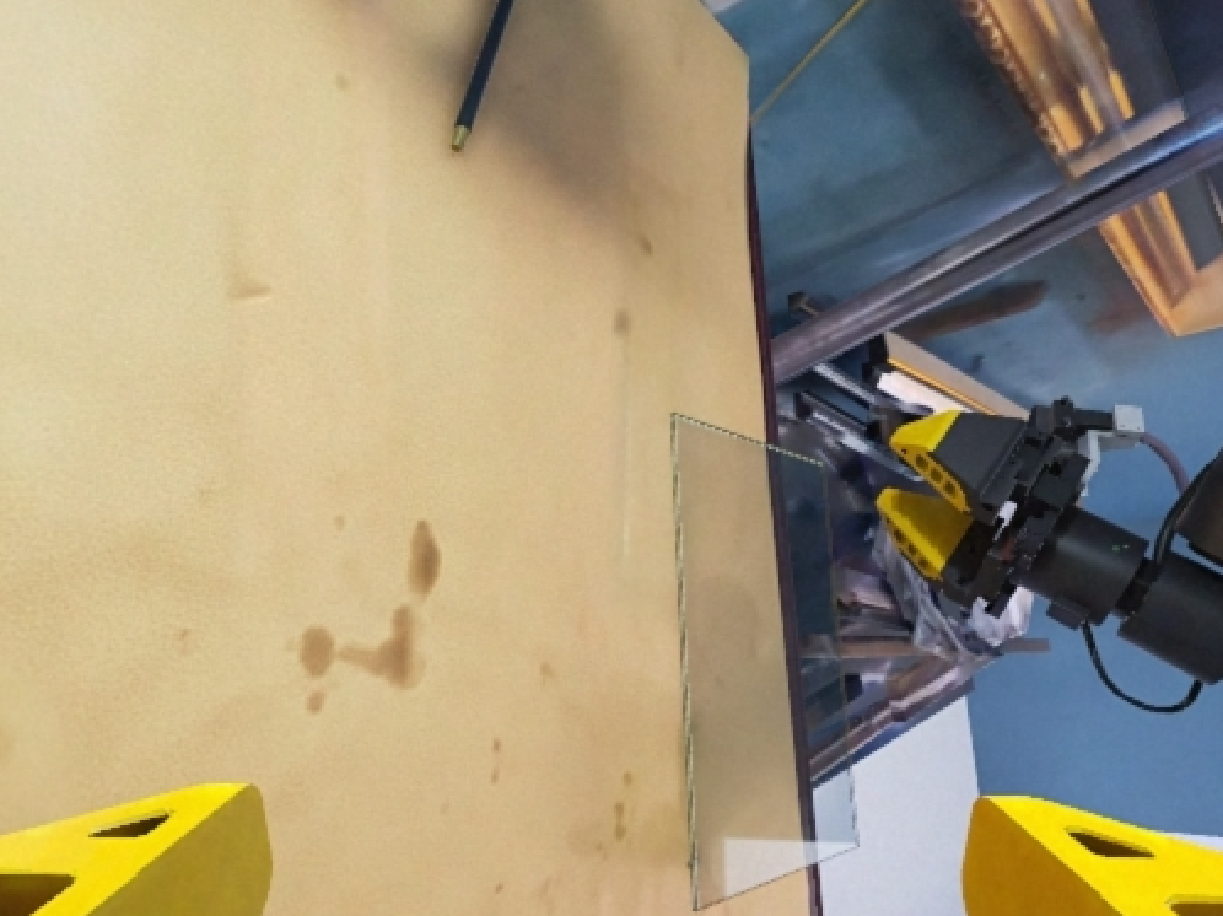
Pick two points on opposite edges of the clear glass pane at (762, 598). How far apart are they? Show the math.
True size ≈ 25.5 cm
Edge pixels: (755, 440), (775, 881)
Size in pixels = √((775 − 755)² + (881 − 440)²) = 441 px
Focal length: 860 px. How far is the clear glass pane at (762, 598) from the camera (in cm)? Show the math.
Distance from the camera = focal length × true size ÷ size in pixels = 860 × 25.5 ÷ 441 = 49.7 cm
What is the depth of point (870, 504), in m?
1.73
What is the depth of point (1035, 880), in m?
0.08
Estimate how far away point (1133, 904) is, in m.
0.07
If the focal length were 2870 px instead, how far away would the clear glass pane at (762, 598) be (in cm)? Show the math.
Distance from the camera = focal length × true size ÷ size in pixels = 2870 × 25.5 ÷ 441 = 166.0 cm
